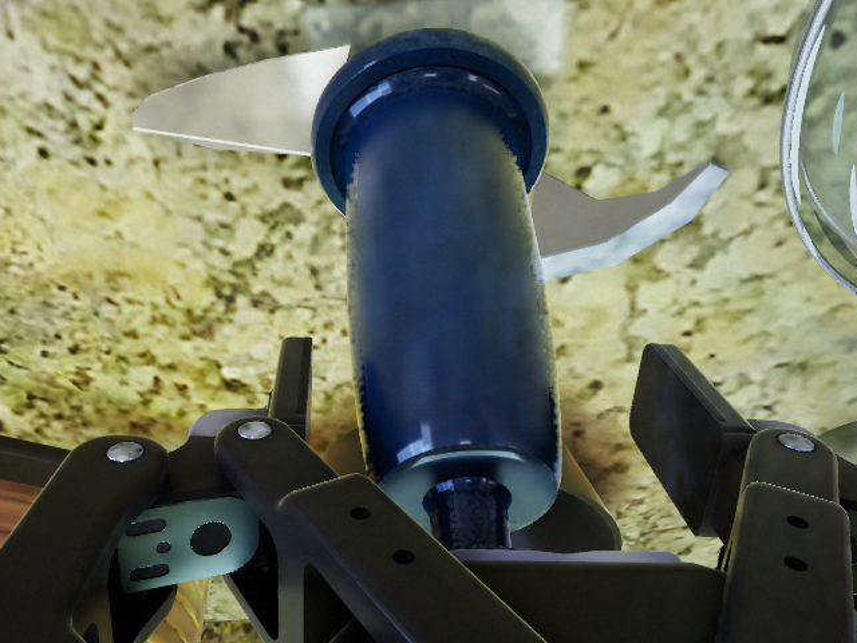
In the gripper frame, how far must I translate up or down so I'm aligned with the spot at x=775, y=415 in cm?
9 cm down
to reach the spot at x=225, y=201 the gripper should move how much each direction in its frame
Answer in cm.
6 cm to the left; 1 cm up; 9 cm forward
Give me the fingertip distance to the spot at x=188, y=54. Answer in cm.
around 12 cm
